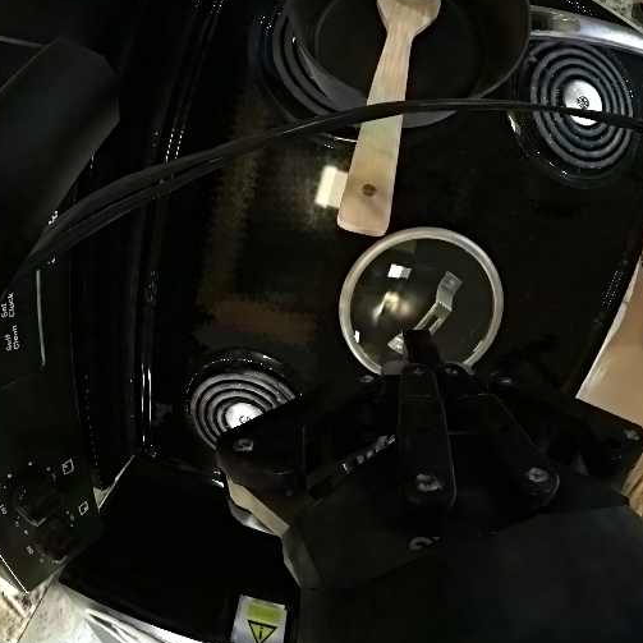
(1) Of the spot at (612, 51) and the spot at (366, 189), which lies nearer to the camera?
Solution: the spot at (366, 189)
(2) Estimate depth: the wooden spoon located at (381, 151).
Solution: 7.5 inches
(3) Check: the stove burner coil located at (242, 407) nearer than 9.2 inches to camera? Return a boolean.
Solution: false
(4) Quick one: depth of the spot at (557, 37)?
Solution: 7.5 inches
